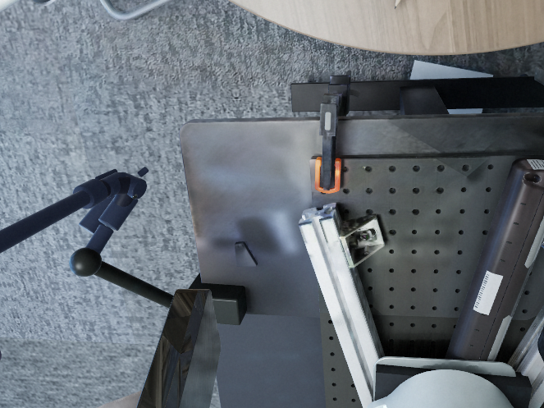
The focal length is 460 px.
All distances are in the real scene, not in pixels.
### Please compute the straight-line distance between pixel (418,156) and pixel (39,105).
1328 mm

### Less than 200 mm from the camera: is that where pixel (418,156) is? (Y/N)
N

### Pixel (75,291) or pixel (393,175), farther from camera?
pixel (75,291)

